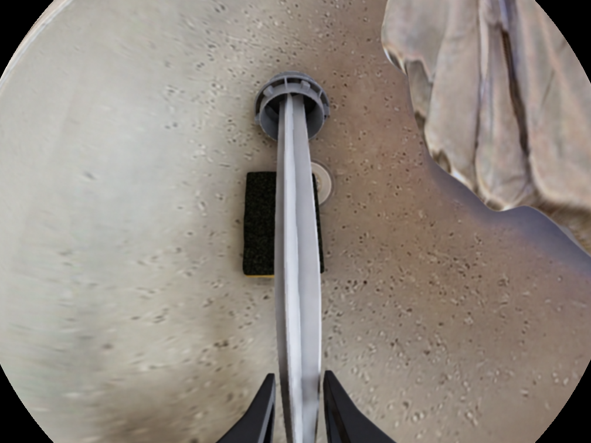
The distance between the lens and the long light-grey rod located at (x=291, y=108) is 0.21 m.
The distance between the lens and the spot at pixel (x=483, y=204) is 0.17 m.
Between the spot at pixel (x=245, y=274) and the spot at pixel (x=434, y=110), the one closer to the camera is the spot at pixel (x=434, y=110).
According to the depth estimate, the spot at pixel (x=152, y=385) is 0.10 m from the camera.
